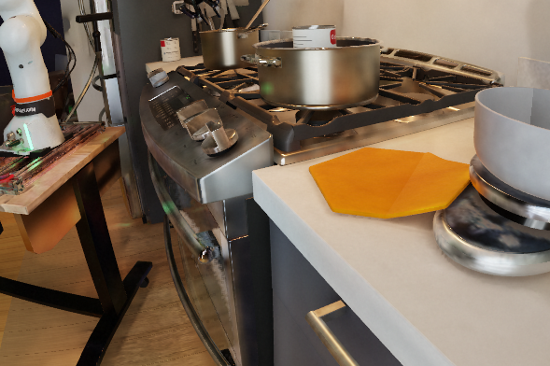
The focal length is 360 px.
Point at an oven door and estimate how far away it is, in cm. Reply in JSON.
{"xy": [227, 266], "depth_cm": 50.6}
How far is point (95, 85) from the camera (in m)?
1.896
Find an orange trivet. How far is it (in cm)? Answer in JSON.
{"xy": [409, 184], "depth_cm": 35.0}
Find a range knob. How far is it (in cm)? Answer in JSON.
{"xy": [228, 138], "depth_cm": 45.8}
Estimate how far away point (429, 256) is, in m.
0.248
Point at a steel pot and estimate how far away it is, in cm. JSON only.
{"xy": [358, 72], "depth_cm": 50.1}
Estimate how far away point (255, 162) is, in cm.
45.2
